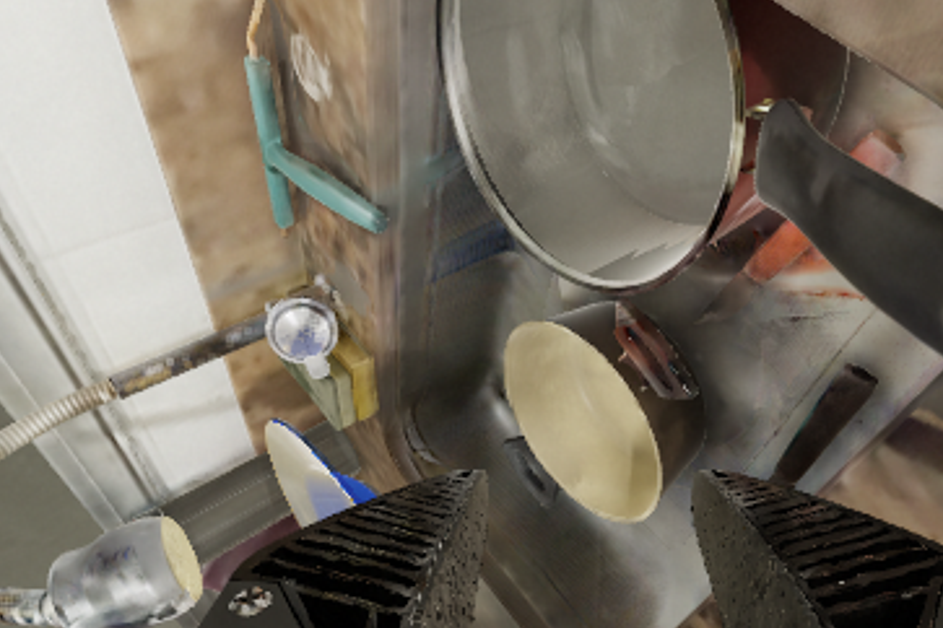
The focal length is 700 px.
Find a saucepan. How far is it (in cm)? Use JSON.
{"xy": [624, 177], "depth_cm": 42.5}
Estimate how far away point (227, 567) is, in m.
0.84
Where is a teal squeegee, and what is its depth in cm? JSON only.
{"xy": [274, 120], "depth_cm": 44.7}
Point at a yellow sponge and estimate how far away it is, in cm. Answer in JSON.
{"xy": [364, 377], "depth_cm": 58.6}
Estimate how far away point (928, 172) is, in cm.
31.1
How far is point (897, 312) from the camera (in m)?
0.20
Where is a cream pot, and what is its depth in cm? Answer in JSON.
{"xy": [570, 406], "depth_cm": 59.7}
